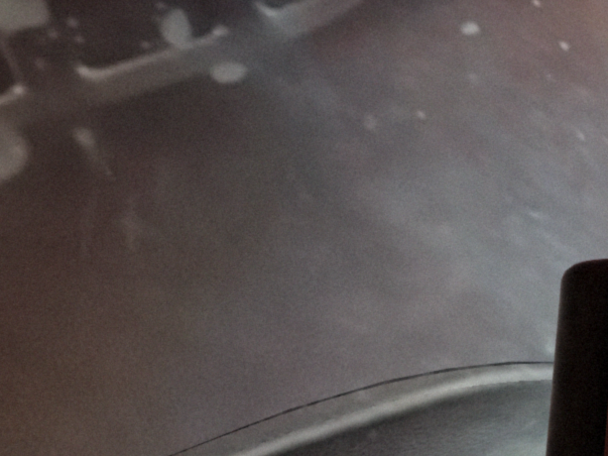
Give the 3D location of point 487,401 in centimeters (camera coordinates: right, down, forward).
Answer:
(4.3, 4.0, 24.1)

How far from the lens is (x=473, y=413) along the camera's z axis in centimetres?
24.2

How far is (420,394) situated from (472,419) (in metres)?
0.02

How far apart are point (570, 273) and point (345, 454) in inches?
5.62

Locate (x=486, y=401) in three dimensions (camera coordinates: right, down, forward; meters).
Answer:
(0.042, 0.040, 0.241)

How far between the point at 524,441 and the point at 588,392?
174 mm

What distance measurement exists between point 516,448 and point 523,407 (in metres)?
0.02

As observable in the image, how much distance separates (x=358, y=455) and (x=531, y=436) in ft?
0.16

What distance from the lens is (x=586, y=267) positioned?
0.10 m

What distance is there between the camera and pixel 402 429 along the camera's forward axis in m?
0.23

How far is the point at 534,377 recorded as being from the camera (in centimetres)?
24.6

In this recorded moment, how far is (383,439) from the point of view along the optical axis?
23.5cm

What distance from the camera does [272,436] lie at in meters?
0.22

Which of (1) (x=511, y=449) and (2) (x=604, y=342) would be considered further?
(1) (x=511, y=449)

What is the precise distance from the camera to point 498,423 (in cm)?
24.9

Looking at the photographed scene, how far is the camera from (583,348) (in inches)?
3.73

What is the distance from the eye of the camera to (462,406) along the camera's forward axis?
0.785 feet

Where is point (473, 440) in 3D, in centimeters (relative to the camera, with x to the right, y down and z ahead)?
(4.1, 5.2, 25.4)
